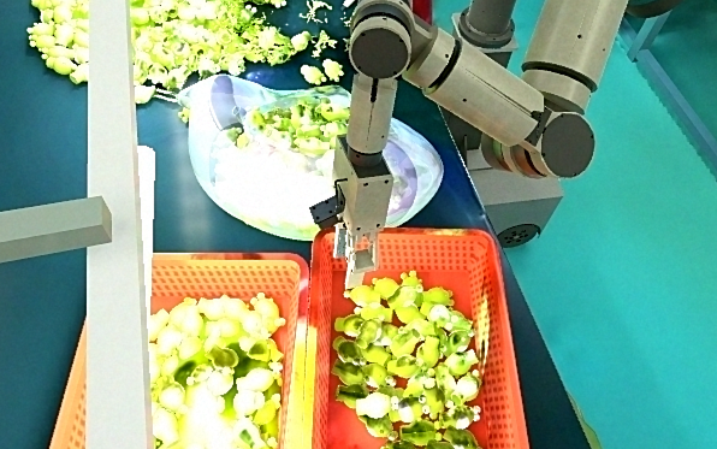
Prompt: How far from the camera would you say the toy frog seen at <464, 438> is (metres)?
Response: I'd say 0.796 m.

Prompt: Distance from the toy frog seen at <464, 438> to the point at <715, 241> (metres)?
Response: It comes to 1.571 m.

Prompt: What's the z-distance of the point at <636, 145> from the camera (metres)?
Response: Close to 2.116 m.

